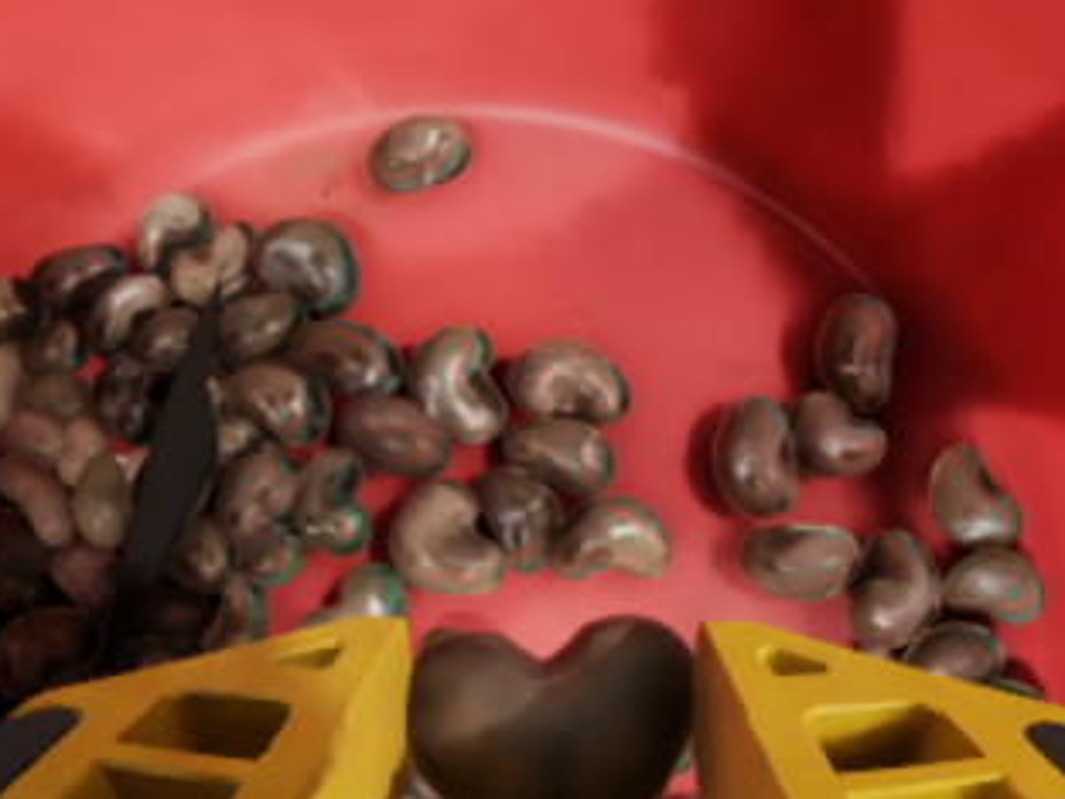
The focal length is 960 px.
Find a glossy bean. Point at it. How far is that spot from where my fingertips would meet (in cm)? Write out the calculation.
Where the fingertips would meet: pixel (546, 659), depth ≈ 9.1 cm
Glossy bean: pixel (759, 452), depth ≈ 24.2 cm
Ahead = object depth - fingertip depth = 24.2 - 9.1 = 15.1 cm
Right of the fingertips ≈ 5.4 cm
Down from the fingertips ≈ 0.0 cm
Straight-line distance = sqrt(ahead^2 + right^2 + down^2) = sqrt(15.1^2 + 5.4^2 + 0.0^2) = 16.0 cm
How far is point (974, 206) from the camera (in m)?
0.23
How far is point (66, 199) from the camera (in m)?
0.27
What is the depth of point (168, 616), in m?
0.23
